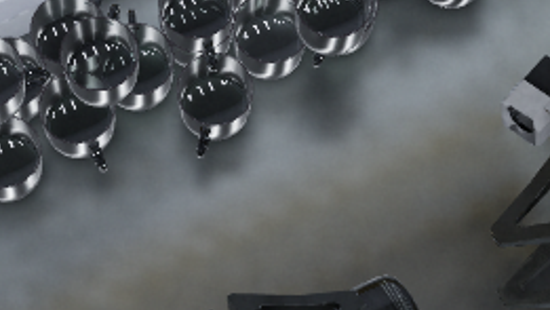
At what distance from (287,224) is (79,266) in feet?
0.49

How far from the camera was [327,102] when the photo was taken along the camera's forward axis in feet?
5.59

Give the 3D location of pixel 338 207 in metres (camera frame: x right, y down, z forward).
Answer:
(0.045, 0.037, 1.683)

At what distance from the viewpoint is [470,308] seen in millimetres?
1666

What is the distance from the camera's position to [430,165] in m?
1.69

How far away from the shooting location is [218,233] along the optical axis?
1.67m

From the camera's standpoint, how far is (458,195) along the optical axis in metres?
1.69

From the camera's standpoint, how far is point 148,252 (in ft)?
5.47

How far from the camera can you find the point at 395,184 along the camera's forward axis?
1689 mm

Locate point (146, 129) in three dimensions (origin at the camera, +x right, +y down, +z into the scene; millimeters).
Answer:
(-92, -18, 1693)

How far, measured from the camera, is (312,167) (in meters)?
1.69

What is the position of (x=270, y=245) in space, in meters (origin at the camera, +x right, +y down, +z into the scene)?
(-0.003, 0.064, 1.673)

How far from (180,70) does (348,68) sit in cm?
12.2

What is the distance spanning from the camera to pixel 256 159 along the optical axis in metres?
1.69
